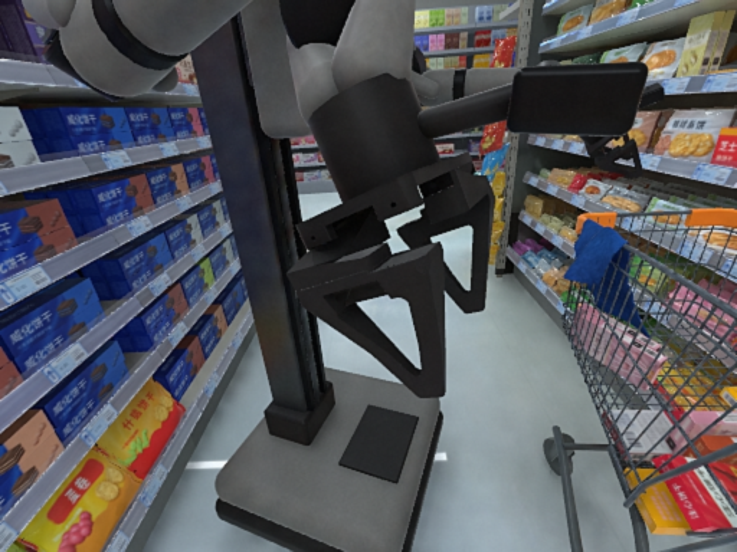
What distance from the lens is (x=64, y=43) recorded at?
0.280m

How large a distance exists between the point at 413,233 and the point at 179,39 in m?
0.217

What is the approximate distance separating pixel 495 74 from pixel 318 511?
964 mm

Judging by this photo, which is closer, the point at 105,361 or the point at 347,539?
the point at 347,539

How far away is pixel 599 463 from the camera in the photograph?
3.382 feet

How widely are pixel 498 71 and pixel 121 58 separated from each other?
64.3 centimetres

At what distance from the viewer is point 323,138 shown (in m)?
0.172

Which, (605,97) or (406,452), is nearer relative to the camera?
(605,97)

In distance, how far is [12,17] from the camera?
0.681m

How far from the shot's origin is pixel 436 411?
101.7 centimetres

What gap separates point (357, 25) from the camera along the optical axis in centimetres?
16.0

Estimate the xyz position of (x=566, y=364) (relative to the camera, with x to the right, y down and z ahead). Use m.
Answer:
(0.792, 0.354, 1.419)

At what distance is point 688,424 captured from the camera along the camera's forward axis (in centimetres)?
52.9

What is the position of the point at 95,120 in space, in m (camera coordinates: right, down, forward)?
(-0.649, -0.372, 0.844)

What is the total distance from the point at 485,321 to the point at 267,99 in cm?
148.0

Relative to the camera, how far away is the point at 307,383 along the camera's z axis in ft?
2.816

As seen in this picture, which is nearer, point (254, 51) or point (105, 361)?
point (254, 51)
